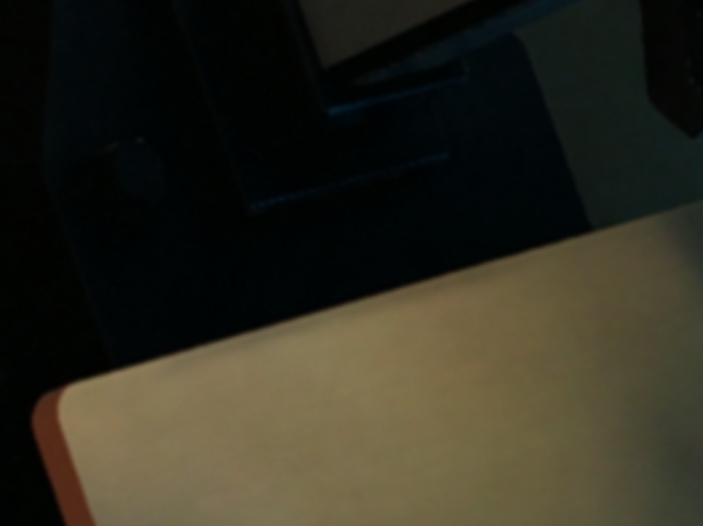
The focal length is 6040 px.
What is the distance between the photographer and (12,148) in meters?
4.64

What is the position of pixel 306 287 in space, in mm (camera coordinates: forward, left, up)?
(4761, 36, -19)

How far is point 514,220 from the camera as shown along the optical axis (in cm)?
495.1

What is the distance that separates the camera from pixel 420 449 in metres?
4.14

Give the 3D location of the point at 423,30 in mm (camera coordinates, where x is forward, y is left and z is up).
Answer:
(4614, -55, 178)

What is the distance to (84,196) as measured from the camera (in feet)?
15.14

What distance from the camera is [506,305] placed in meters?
4.24

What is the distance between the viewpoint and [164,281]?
4.66 meters

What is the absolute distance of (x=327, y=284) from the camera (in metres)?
4.78

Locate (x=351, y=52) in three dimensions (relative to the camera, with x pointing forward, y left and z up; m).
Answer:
(4.664, 0.000, 0.163)

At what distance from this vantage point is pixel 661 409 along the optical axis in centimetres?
431.9

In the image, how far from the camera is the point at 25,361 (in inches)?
185.62
